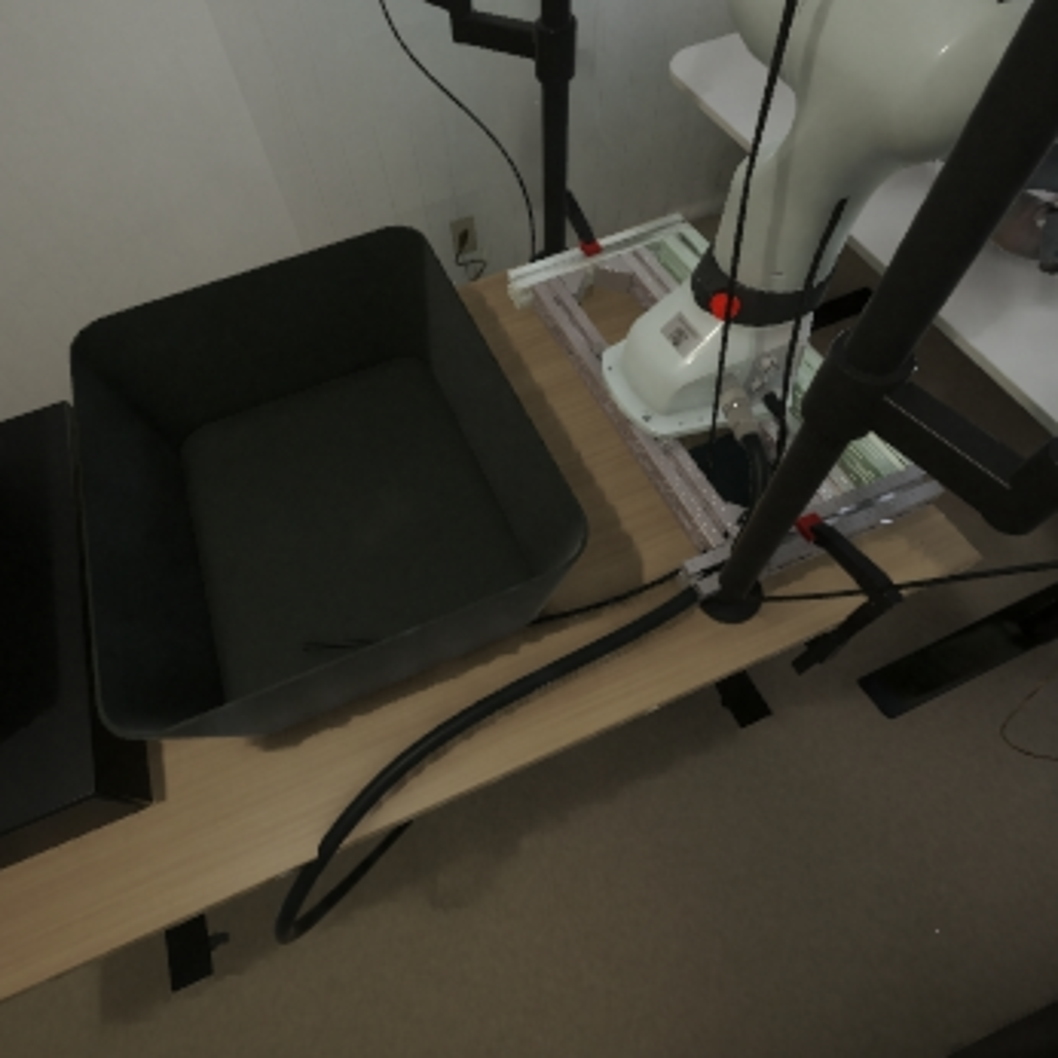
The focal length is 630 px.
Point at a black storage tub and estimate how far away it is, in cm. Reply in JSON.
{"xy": [206, 573], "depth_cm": 67.3}
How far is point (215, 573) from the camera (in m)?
0.672
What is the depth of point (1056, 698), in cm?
121.7
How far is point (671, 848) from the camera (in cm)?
115.3
